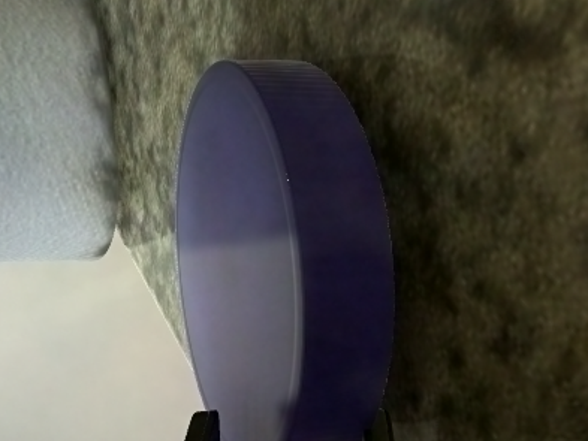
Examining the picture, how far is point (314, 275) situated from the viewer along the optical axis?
0.144m

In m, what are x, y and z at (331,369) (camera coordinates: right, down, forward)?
(0.008, 0.032, 0.149)

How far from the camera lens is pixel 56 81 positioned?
1.073 ft

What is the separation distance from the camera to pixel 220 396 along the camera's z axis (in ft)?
0.675

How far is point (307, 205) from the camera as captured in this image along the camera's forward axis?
5.76 inches

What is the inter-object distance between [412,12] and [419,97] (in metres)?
0.019

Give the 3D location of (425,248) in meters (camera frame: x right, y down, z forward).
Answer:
(0.032, 0.007, 0.169)

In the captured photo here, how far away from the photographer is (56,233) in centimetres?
35.9

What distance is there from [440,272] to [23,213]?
0.240m

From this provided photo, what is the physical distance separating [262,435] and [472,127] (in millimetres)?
90

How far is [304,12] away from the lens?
19.7cm

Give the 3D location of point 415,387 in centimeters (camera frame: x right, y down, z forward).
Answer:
(3.2, 4.4, 18.0)

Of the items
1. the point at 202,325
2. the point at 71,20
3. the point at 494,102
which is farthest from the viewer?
the point at 71,20

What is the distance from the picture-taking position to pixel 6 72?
1.035ft

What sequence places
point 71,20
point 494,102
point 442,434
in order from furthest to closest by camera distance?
point 71,20 > point 442,434 > point 494,102

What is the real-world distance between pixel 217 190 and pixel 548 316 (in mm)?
95

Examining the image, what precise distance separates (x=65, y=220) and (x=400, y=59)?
237 mm

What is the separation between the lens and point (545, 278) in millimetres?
139

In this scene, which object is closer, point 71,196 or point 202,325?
point 202,325

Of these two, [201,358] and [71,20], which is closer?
[201,358]

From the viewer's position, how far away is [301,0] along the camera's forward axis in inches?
7.76

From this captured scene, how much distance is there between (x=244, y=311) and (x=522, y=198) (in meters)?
0.076

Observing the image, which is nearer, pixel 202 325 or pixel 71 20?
pixel 202 325
